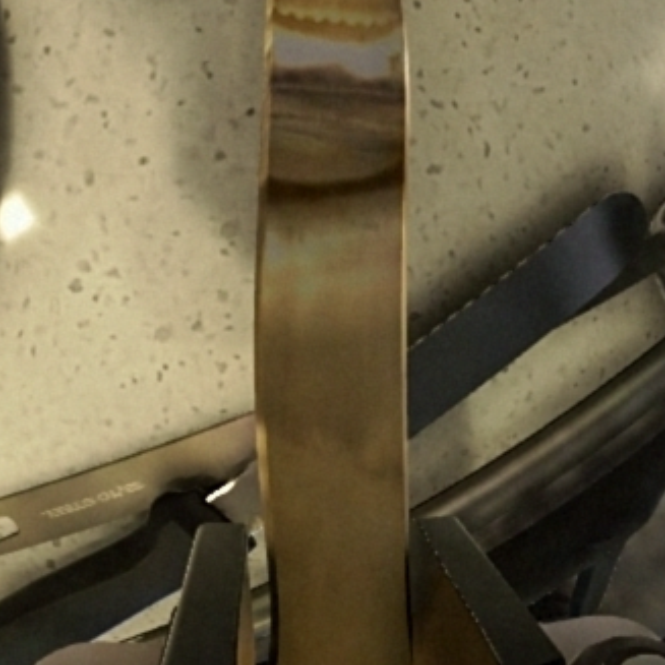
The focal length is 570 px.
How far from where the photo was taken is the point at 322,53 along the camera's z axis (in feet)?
0.235

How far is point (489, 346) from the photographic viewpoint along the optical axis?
0.519 feet

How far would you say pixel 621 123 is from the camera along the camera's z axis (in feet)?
0.513

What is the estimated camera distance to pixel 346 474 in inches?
2.57

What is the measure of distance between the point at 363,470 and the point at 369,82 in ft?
0.165

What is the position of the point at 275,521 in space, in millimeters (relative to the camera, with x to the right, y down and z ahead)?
(-6, 22, 64)

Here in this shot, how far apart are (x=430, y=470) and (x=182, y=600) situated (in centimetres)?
14.5

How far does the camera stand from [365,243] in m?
0.068

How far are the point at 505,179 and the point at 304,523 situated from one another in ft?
0.402

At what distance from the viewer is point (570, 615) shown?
0.178 meters

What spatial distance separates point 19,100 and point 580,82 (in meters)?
0.157

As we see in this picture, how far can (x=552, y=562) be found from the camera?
158 mm

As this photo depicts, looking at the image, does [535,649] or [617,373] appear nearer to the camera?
[535,649]

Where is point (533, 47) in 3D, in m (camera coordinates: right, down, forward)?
(0.059, -0.079, 0.141)

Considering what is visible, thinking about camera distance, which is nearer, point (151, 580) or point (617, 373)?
point (151, 580)

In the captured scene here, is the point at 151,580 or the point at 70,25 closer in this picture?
the point at 70,25

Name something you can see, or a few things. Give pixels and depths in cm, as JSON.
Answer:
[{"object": "stove grates", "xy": [582, 550], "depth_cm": 15.7}]

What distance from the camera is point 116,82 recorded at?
11.9cm
